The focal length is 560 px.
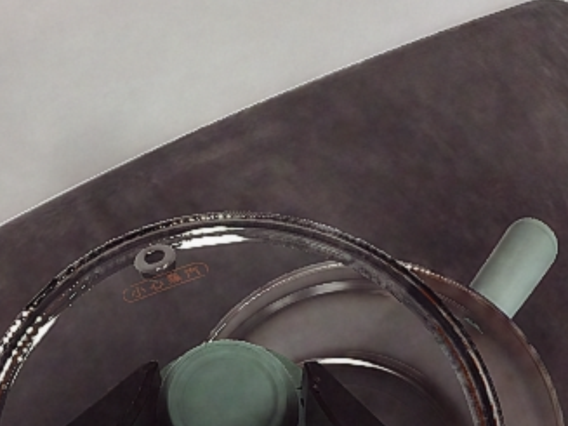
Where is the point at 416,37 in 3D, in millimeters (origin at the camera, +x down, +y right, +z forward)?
(-200, 151, 604)

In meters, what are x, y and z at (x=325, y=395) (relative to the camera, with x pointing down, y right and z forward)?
(0.035, 0.008, 0.102)

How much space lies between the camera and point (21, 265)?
15.55 inches

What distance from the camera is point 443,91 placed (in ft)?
1.77

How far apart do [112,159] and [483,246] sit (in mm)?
317

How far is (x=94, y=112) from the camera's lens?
0.42 m

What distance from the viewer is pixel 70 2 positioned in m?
0.34

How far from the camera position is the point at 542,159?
49.1cm

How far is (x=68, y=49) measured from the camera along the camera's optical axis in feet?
1.19

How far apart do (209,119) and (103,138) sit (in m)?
0.10

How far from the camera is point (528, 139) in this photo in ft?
1.66

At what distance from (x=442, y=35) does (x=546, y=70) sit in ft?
0.42

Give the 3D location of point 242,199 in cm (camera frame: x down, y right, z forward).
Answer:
(-1.1, -3.3, 44.2)

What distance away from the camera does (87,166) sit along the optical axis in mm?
450

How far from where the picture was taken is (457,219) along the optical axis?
440 millimetres

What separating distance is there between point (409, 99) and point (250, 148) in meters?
0.17
